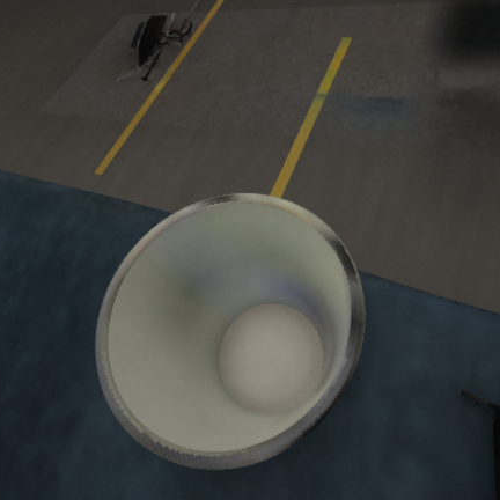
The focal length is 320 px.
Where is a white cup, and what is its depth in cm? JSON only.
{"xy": [260, 296], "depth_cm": 16.1}
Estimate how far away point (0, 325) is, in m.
0.206
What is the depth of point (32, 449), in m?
0.165
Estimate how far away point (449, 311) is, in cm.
15.3
